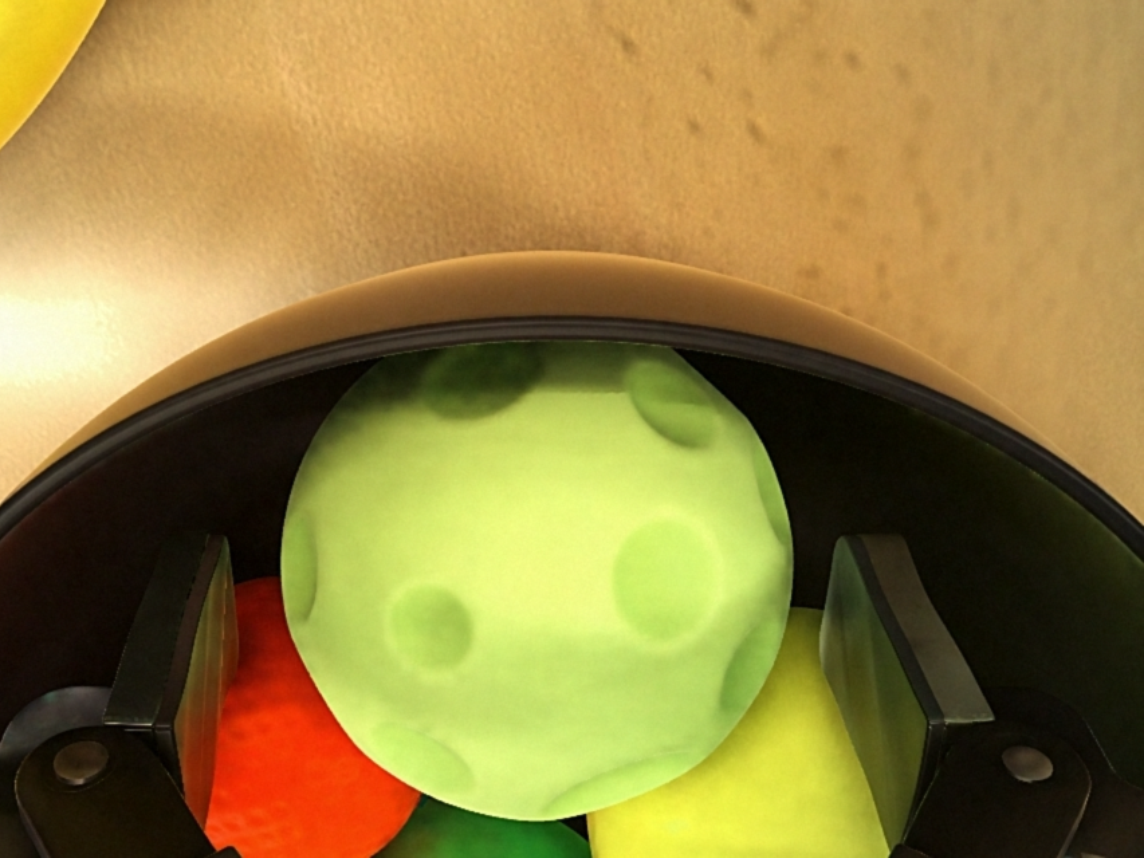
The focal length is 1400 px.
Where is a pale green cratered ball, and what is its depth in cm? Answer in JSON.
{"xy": [514, 630], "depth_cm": 15.0}
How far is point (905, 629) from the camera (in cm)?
15.7
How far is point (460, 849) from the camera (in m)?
0.203
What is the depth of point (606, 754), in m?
0.157
